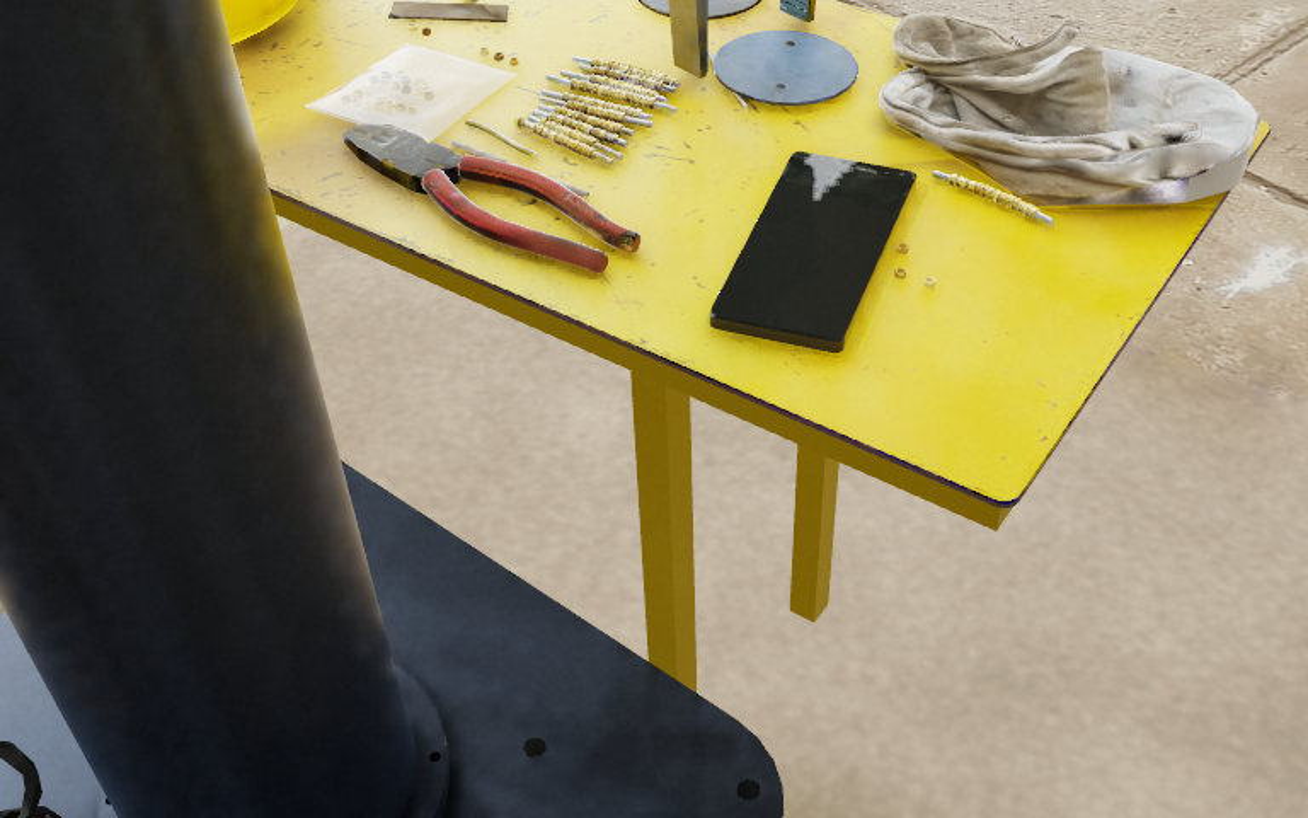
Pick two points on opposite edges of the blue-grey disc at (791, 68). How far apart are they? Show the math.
Actual span ≈ 8.7 cm
Opposite edges: (714, 68), (857, 68)
Span in the image = 857 − 714 = 143 px
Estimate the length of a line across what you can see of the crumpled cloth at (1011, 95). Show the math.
Actual span ≈ 21.8 cm
Opposite edges: (892, 46), (1234, 187)
Span in the image = √((1234 − 892)² + (187 − 46)²) = 370 px
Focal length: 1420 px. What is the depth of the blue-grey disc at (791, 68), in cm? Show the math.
Depth = focal length × actual span ÷ span in the image = 1420 × 8.7 ÷ 143 = 86.4 cm
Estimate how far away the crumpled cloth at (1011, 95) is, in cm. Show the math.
Depth = focal length × actual span ÷ span in the image = 1420 × 21.8 ÷ 370 = 83.7 cm
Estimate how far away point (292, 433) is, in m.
0.574
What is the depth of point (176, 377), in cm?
50.7
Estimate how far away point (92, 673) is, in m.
0.597
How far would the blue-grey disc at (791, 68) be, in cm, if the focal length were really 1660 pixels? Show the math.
Depth = focal length × actual span ÷ span in the image = 1660 × 8.7 ÷ 143 = 101.0 cm
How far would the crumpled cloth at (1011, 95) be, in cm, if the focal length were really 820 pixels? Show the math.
Depth = focal length × actual span ÷ span in the image = 820 × 21.8 ÷ 370 = 48.3 cm
